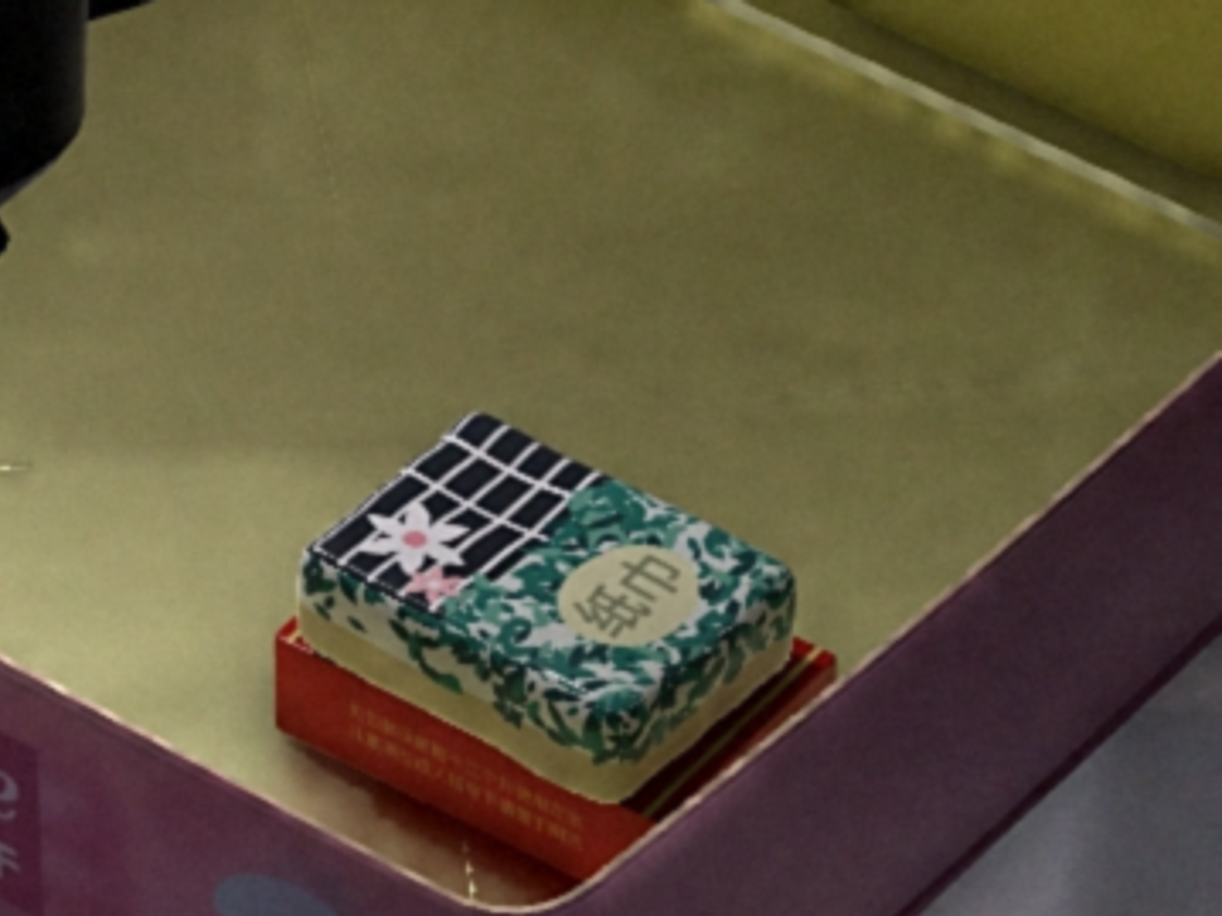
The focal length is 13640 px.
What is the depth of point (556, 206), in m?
2.536
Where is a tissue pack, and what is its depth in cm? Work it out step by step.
Location: (430, 583)
Opposite edges: (357, 505), (733, 707)
Apparent span = sqrt((733 - 357)**2 + (707 - 505)**2) = 427 px
Actual span ~ 7.6 cm
Depth = focal length * actual span / apparent span = 13640 * 7.6 / 427 = 242.8 cm
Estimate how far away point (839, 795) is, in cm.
235.6
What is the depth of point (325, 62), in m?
2.569
